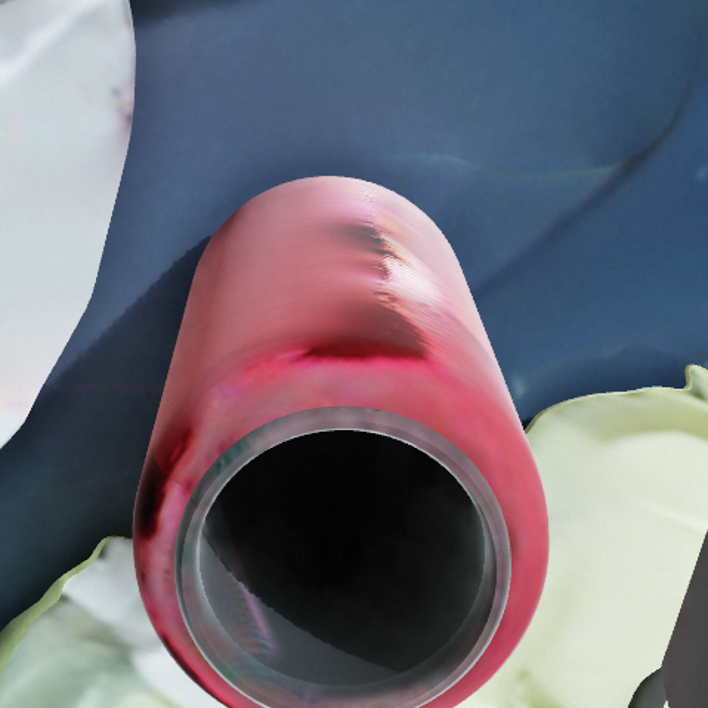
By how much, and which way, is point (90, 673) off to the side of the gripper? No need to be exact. Left by 5 centimetres.
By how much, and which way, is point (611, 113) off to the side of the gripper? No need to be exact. Right by 6 centimetres.
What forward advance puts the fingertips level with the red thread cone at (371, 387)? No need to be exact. 1 centimetre.
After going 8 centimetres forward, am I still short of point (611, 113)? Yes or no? Yes.
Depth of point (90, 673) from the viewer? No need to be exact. 25 centimetres.
